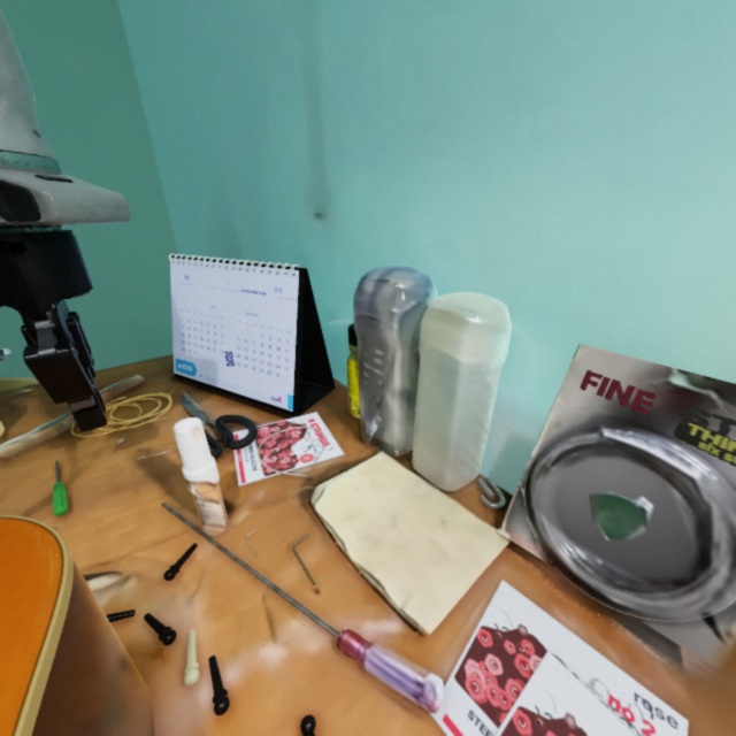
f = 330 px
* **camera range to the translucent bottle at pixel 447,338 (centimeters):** 25
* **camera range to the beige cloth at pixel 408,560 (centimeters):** 24
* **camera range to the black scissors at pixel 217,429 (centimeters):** 38
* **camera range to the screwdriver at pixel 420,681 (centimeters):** 17
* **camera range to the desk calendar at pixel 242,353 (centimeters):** 45
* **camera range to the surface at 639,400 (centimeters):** 20
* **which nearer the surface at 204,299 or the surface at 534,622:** surface at 534,622
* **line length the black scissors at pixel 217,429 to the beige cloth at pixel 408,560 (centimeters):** 26
